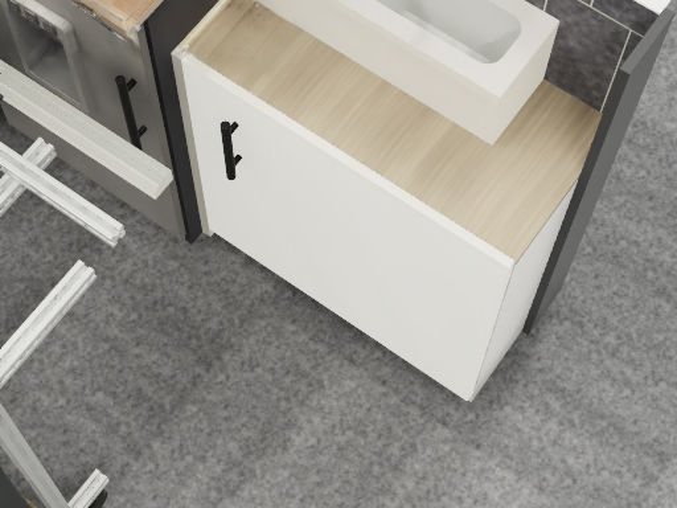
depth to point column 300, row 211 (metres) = 1.72
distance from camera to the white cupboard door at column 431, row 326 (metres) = 1.75
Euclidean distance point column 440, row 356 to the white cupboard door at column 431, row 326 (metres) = 0.08
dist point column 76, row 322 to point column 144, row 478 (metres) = 0.26
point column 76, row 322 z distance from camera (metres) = 1.96
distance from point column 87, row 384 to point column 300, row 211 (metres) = 0.44
